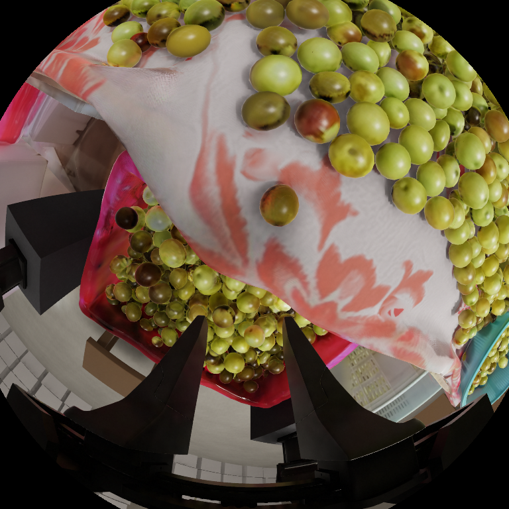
(1) find the forward offset of the round fruit at pixel column 272, row 206 from the fingertips along the approach axis
A. 2.0 inches B. 3.9 inches C. 14.9 inches D. 7.7 inches
Solution: A. 2.0 inches
(2) find the forward offset of the surface at column 331, row 46 from the fingertips along the approach axis
A. 5.9 inches B. 3.0 inches C. 1.5 inches D. 0.8 inches
Solution: B. 3.0 inches
(3) find the forward offset of the surface at column 381, row 132 from the fingertips along the approach axis
A. 2.5 inches B. 4.0 inches
Solution: A. 2.5 inches
(4) find the forward offset of the surface at column 466, row 320 from the fingertips along the approach axis
A. 1.8 inches B. 3.2 inches C. 0.6 inches D. 1.0 inches
Solution: C. 0.6 inches
